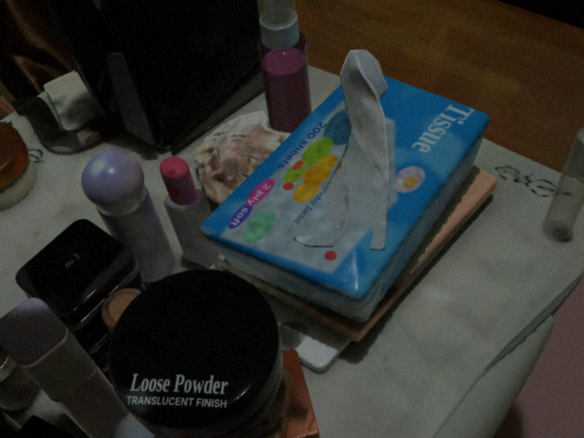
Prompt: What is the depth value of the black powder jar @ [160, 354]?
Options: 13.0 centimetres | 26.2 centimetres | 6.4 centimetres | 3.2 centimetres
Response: 26.2 centimetres

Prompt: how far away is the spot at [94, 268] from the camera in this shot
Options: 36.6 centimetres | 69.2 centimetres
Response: 36.6 centimetres

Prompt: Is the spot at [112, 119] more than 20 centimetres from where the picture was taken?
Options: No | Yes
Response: Yes

